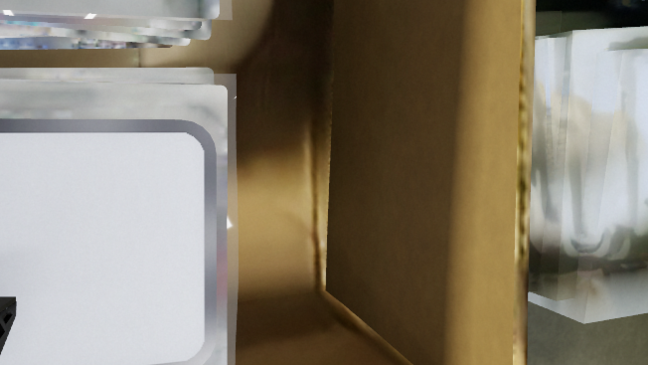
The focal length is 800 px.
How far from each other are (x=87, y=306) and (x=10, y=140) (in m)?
0.052

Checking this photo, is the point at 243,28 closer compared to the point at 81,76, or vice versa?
the point at 81,76

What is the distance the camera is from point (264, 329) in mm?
407

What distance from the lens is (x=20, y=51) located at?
1.312 ft

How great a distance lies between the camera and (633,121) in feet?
3.198

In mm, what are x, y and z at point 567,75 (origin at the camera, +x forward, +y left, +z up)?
(997, -303, 134)

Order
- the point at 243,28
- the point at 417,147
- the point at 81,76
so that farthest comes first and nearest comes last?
the point at 243,28
the point at 417,147
the point at 81,76

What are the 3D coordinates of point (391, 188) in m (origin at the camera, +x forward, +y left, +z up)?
(0.382, -0.032, -0.003)

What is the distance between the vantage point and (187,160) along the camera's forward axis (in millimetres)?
241

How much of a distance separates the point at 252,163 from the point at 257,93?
3.9 centimetres

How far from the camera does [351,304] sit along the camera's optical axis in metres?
0.430

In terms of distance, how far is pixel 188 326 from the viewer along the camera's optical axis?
0.808 feet

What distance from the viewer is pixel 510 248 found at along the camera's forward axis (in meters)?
0.283

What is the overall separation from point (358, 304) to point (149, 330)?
19.3 cm

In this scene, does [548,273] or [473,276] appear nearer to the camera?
[473,276]

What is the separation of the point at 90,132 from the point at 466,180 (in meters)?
0.149

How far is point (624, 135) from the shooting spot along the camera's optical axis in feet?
3.192

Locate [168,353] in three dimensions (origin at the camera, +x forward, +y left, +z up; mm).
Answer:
(245, 47, -52)

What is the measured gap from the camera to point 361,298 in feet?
1.367

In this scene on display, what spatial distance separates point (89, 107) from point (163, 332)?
0.071m

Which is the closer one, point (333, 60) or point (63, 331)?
point (63, 331)

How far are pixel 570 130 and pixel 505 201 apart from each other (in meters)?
0.753

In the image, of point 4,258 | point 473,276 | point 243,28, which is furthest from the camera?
point 243,28
